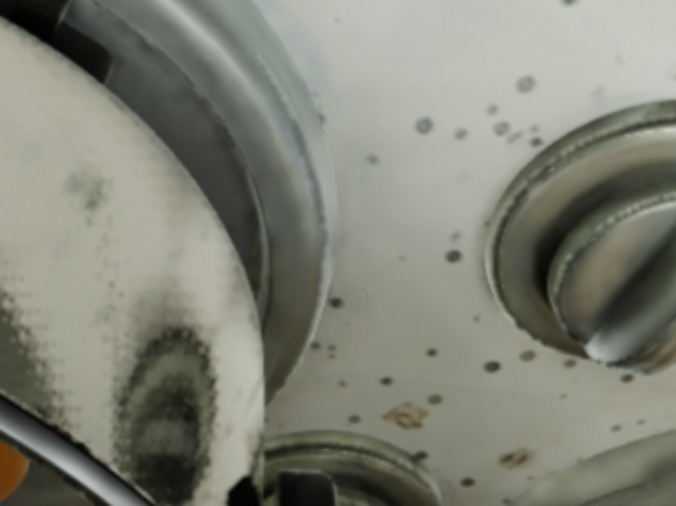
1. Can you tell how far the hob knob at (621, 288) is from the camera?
14.4 cm
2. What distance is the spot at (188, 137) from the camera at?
13.1 cm
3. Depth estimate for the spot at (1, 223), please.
6.8 cm
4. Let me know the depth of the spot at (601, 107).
13.6 cm
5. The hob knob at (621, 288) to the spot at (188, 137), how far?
7.4 cm
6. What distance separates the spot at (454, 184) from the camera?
14.4 cm
